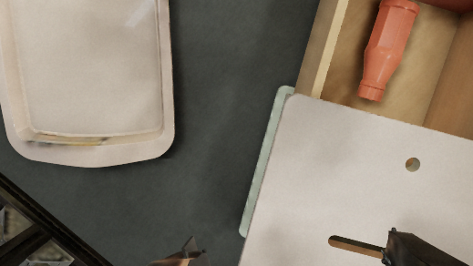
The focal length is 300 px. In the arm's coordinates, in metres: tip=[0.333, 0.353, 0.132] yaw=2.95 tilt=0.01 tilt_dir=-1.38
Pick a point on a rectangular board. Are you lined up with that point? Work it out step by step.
Rectangular board: at (105, 96)
Spot straight below the gripper: (286, 191)
Offset right in the image ≈ -0.153 m
Offset up in the image ≈ 0.045 m
Image right, in the arm's axes = (cos(yaw), sin(yaw)) = (cos(2.95), sin(2.95)) = (-0.982, 0.190)
Image up, in the arm's axes = (-sin(yaw), cos(yaw)) = (-0.190, -0.982)
Move = offset right * image right + offset up * image up = -0.153 * (-0.982, 0.190) + 0.045 * (-0.190, -0.982) = (0.142, -0.073) m
Target = tip + move = (0.333, 0.353) + (0.142, -0.073) = (0.475, 0.280) m
Distance to move = sqrt(0.142^2 + (-0.073)^2) = 0.160 m
Lined up (within 0.02 m)? 0.160 >= 0.02, so no
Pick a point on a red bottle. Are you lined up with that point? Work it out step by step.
Red bottle: at (398, 29)
Spot straight below the gripper: (286, 191)
Offset right in the image ≈ 0.085 m
Offset up in the image ≈ 0.096 m
Image right, in the arm's axes = (cos(yaw), sin(yaw)) = (cos(2.95), sin(2.95)) = (-0.982, 0.190)
Image up, in the arm's axes = (-sin(yaw), cos(yaw)) = (-0.190, -0.982)
Move = offset right * image right + offset up * image up = 0.085 * (-0.982, 0.190) + 0.096 * (-0.190, -0.982) = (-0.102, -0.078) m
Target = tip + move = (0.333, 0.353) + (-0.102, -0.078) = (0.231, 0.275) m
Distance to move = sqrt((-0.102)^2 + (-0.078)^2) = 0.128 m
Lined up (within 0.02 m)? 0.128 >= 0.02, so no
